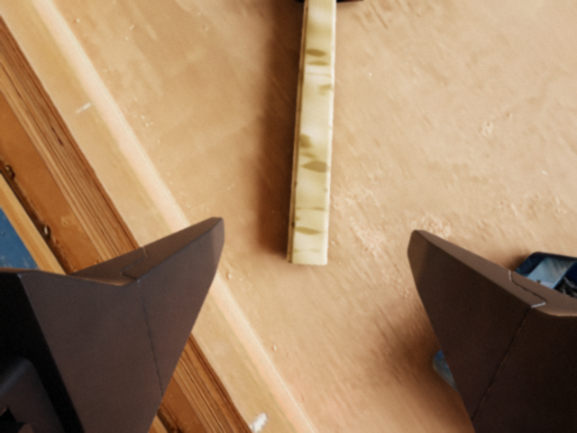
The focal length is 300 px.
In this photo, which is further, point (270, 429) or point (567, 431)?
point (270, 429)

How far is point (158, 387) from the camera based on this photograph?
2.92 inches

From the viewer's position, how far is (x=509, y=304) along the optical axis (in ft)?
0.209

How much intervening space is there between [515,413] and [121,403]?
3.18 inches

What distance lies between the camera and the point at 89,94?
208 millimetres

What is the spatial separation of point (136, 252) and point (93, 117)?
182mm

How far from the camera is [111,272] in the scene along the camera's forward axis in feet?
0.207

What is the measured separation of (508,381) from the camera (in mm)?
64

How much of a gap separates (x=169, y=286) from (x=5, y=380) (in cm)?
3.5

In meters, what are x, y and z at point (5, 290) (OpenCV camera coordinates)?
(-0.036, 0.009, 0.038)

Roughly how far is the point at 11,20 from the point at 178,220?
0.609ft

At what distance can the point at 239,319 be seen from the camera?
200 mm

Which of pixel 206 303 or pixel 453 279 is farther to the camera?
pixel 206 303

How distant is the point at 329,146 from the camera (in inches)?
7.39

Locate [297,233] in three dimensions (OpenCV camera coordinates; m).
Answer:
(0.005, 0.010, 0.184)

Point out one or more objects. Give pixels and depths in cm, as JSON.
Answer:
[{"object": "hammer", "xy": [315, 205], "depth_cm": 18.5}]

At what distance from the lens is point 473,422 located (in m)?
0.074

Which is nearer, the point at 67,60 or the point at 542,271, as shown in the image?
the point at 542,271
